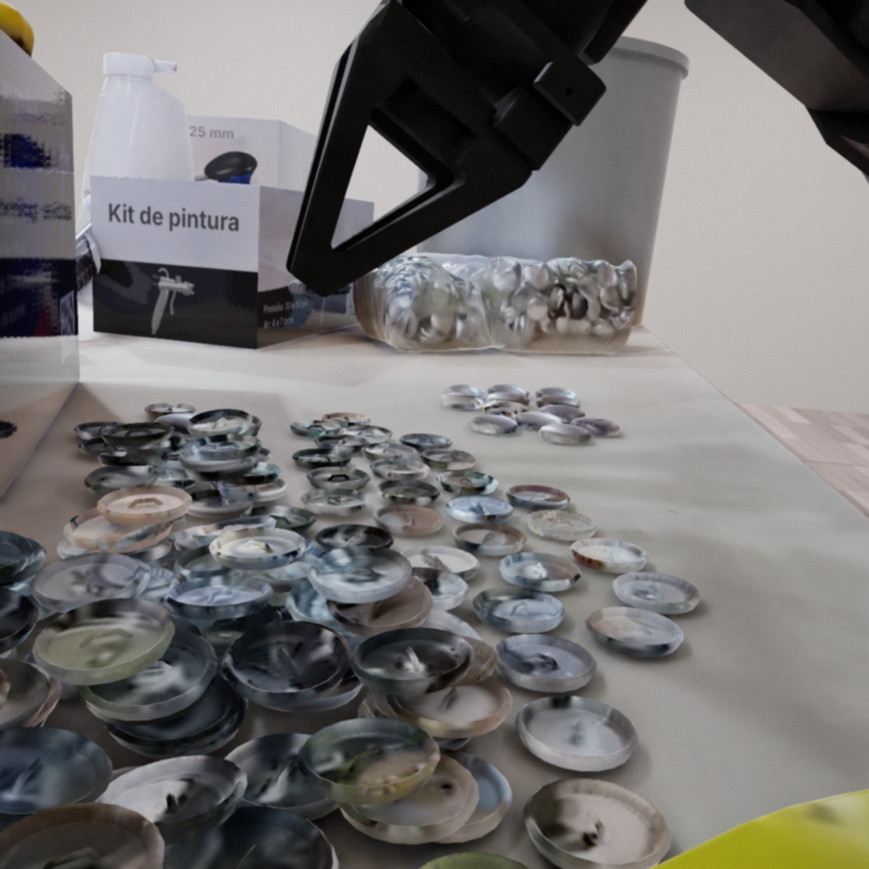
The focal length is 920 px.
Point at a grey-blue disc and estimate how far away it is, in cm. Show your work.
Pixel: (527, 617)
Endpoints: (475, 609), (564, 609)
Size in pixels = 564 - 475 = 89 px
Actual size ≈ 2.0 cm
Distance = focal length * actual size / size in pixels = 920 * 2.0 / 89 = 20.7 cm
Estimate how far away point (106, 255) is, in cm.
59.0
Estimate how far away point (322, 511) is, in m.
0.260
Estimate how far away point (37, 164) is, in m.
0.315
